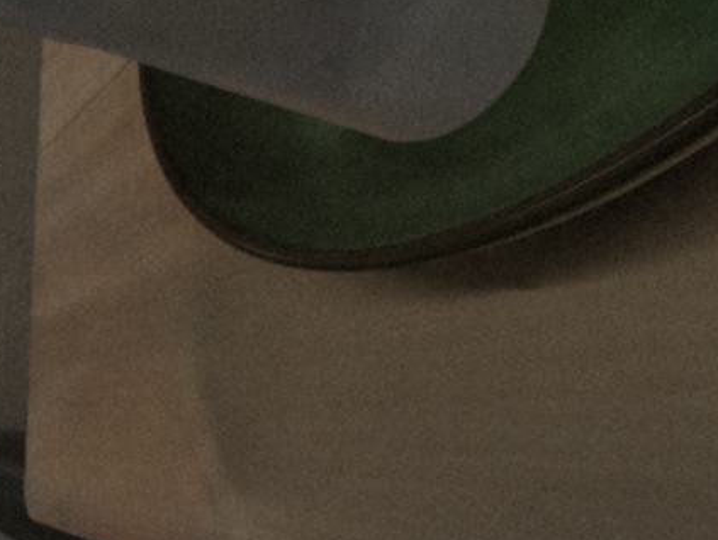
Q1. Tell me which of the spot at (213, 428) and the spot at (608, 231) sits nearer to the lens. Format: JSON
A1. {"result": "spot at (608, 231)"}

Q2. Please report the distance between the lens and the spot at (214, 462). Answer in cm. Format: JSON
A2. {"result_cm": 21.4}

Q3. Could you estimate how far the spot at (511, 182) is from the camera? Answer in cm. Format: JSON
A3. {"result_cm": 13.3}

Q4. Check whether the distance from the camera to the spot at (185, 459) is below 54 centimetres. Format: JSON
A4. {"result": true}

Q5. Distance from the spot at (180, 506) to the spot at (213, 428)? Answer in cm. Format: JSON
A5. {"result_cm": 4.5}

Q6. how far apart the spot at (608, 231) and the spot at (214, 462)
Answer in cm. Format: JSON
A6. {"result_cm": 17.5}

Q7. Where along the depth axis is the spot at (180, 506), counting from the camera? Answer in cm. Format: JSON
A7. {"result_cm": 22.4}

